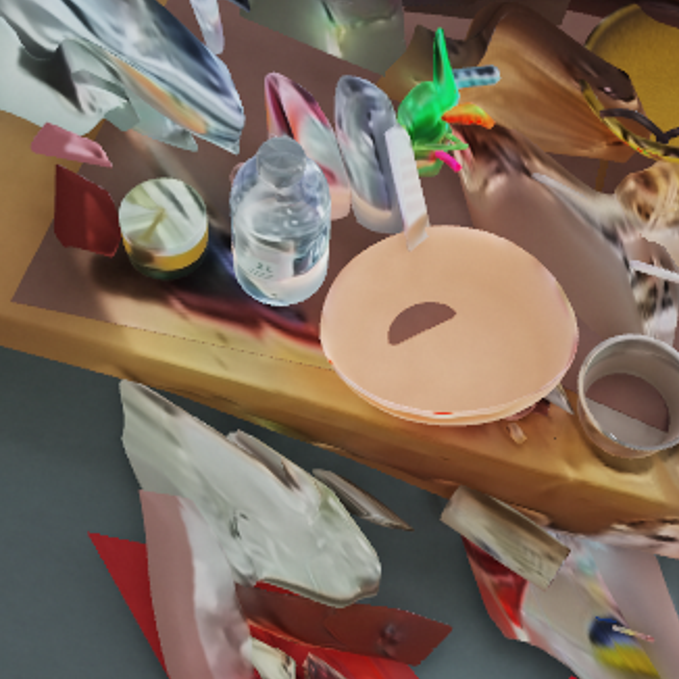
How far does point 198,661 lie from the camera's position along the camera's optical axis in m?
0.937

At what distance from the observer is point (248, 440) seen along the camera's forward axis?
0.962 metres

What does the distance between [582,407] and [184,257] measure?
34.6 centimetres

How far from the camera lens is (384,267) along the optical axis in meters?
0.955

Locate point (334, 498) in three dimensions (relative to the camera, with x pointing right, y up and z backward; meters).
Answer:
(-0.002, -0.130, -0.936)

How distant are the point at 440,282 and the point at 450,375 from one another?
0.299 feet

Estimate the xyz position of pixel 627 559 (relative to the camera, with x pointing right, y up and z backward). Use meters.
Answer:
(0.253, -0.192, -0.980)

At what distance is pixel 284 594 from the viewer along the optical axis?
0.939m

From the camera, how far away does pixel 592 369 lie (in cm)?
91.8

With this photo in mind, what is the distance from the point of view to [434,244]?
96.0cm

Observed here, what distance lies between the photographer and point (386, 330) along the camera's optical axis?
950mm

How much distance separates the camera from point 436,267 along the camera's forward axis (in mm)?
967

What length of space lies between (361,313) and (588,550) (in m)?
0.290

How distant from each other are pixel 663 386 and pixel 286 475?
0.320 metres
